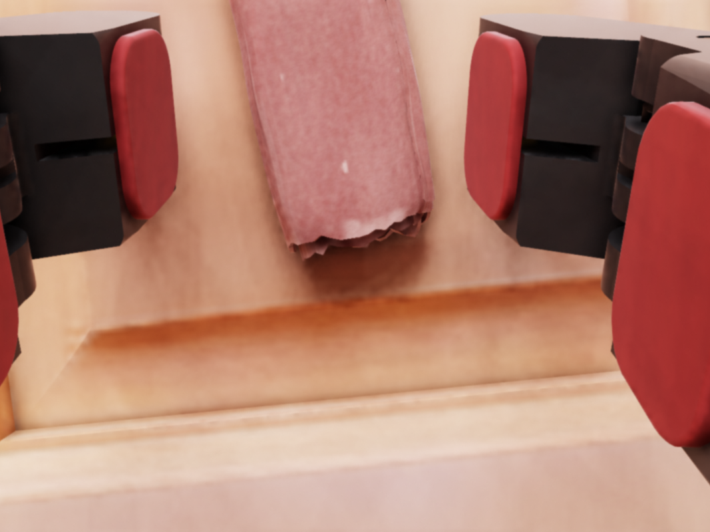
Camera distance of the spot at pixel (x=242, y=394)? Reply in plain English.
The depth of the spot at pixel (x=242, y=394) is 19.1 centimeters.
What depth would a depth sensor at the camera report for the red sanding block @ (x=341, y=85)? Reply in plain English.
From where the picture was taken, the red sanding block @ (x=341, y=85) is about 15.9 centimeters away.
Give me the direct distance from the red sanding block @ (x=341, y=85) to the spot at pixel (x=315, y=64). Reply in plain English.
The Euclidean distance from the red sanding block @ (x=341, y=85) to the spot at pixel (x=315, y=64) measures 0.7 centimeters.
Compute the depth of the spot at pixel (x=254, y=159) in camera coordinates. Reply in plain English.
In this image, the depth of the spot at pixel (x=254, y=159) is roughly 18.2 centimeters.
